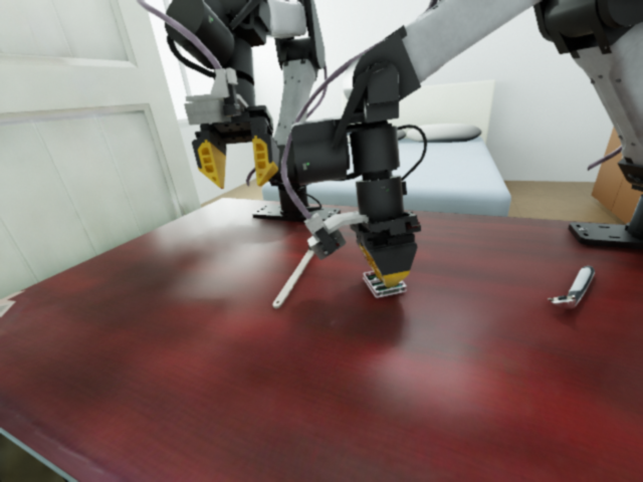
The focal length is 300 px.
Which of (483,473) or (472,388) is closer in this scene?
(483,473)

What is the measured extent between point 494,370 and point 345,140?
0.923 ft

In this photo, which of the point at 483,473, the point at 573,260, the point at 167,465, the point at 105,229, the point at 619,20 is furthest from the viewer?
the point at 105,229

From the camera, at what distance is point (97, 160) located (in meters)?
0.598

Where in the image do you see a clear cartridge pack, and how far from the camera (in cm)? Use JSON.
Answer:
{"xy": [383, 293], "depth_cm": 39.1}

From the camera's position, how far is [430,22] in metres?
0.293

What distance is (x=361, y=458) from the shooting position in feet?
0.729

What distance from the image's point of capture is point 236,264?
50.4cm

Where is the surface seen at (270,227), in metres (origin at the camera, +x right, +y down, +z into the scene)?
(-0.109, -0.029, 0.640)

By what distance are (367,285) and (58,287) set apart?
1.622ft

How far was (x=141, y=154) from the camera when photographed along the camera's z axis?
677 mm

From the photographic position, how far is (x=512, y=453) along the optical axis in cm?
21.7

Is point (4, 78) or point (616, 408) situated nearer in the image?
point (616, 408)

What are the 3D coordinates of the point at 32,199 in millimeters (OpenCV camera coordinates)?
(-497, -72, 513)

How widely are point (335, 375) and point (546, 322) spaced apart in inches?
9.51

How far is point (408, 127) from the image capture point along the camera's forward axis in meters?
0.370

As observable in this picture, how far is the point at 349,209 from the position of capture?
70.1 cm

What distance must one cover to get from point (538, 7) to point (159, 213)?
78.7 cm
